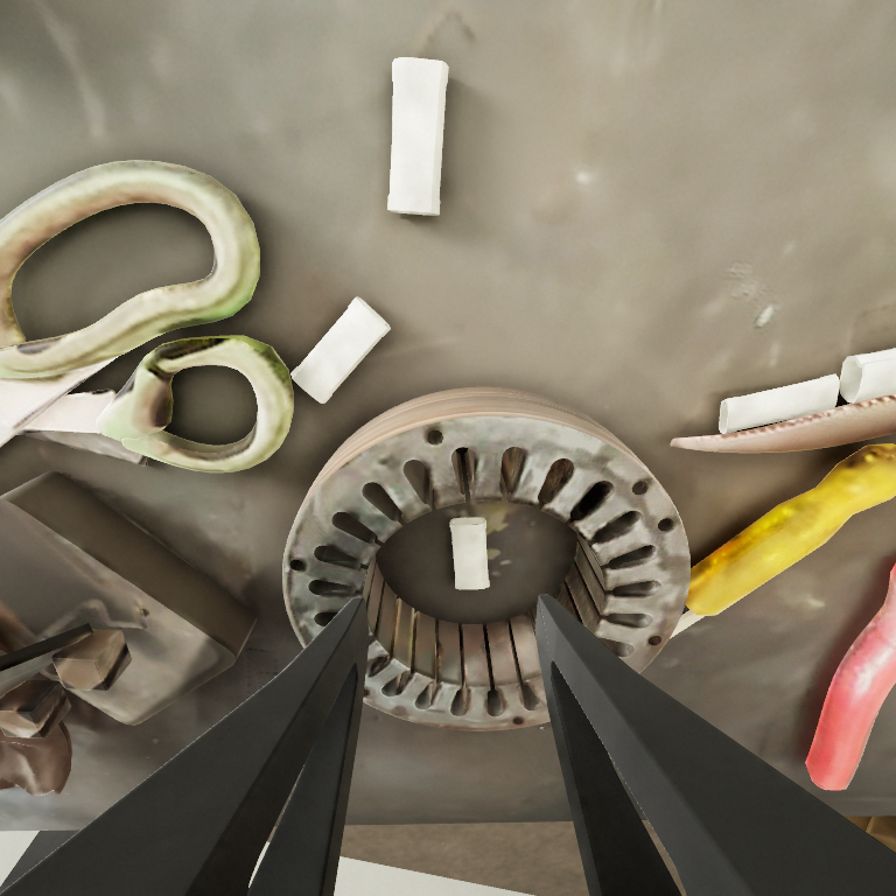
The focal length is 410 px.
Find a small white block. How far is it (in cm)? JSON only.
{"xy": [418, 183], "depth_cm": 10.6}
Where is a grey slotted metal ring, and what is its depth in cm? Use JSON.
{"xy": [323, 569], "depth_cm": 12.9}
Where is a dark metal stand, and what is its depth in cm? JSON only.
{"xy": [90, 580], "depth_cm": 14.4}
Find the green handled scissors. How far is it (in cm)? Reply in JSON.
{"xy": [23, 379], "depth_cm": 13.0}
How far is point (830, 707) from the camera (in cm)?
17.7
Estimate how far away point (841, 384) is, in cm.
12.9
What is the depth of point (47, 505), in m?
0.139
